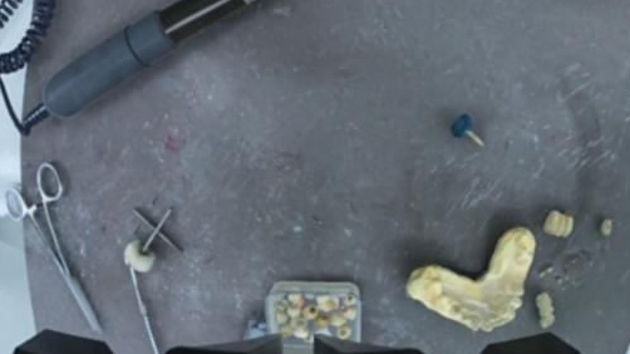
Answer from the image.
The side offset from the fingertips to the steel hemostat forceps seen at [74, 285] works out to 0.157 m to the left.
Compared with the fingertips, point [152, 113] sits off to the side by 0.085 m to the left.
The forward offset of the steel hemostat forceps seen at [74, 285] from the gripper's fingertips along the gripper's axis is 0.046 m.
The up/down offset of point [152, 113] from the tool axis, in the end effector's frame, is 0.118 m up.
